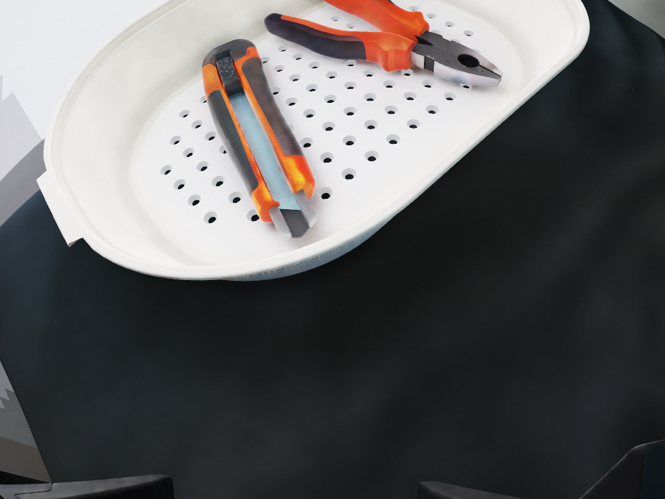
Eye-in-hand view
Input: From where this photo was taken, how far away is the utility knife seen at column 275, row 201? (Unit: cm) Just the number.
Output: 19.3
Input: i need the depth for the orange pliers seen at column 364, row 0
(Unit: cm) Just the number.
Output: 25.8
Input: How far back from the lens is the surface at column 578, row 431? (Unit: cm) Just the number.
Output: 14.8
Input: Estimate the distance from the camera to the surface at column 597, row 320. (Unit: cm) Just the number.
Output: 16.9
Input: How far does the camera sit from the surface at column 433, row 87? (Unit: cm) Just the number.
Output: 24.1
Input: the depth at the surface at column 255, row 276? (Unit: cm) Just the number.
Output: 16.8
Input: Let me know the depth of the surface at column 456, row 454. (Unit: cm) Just the number.
Output: 15.1
